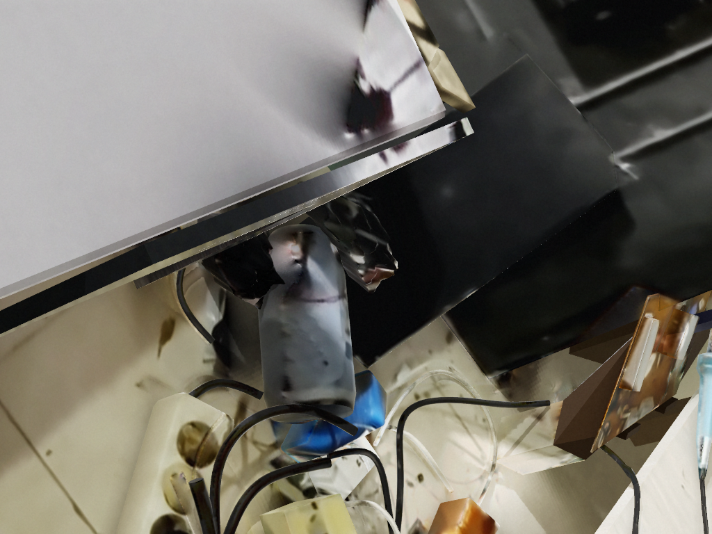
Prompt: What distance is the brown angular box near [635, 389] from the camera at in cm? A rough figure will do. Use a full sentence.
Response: The image puts the brown angular box near [635, 389] at a depth of 139 cm.

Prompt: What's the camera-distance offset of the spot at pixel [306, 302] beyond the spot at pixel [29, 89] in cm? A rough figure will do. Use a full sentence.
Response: With the spot at pixel [29, 89] set to zero depth, the spot at pixel [306, 302] sits at 48 cm.

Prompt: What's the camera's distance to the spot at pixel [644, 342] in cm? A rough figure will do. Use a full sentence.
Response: The spot at pixel [644, 342] sits 138 cm from the camera.

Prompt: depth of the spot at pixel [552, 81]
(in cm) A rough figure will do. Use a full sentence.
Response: The range from the camera to the spot at pixel [552, 81] is 131 cm.

